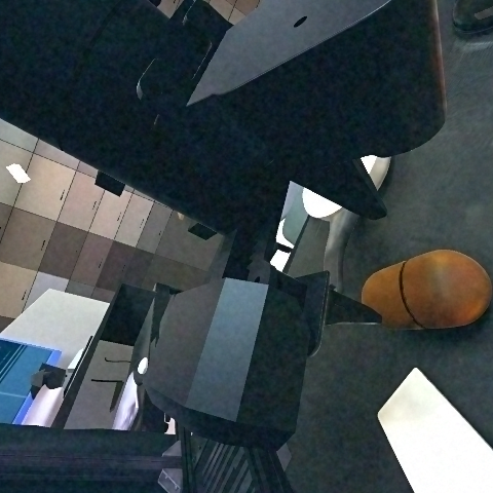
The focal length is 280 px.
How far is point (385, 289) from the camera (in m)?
0.171
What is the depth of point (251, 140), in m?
0.071
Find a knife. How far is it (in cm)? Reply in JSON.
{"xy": [422, 456], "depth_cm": 15.6}
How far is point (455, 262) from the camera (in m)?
0.146
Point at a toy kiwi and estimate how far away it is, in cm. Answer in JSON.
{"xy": [456, 295], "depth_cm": 14.0}
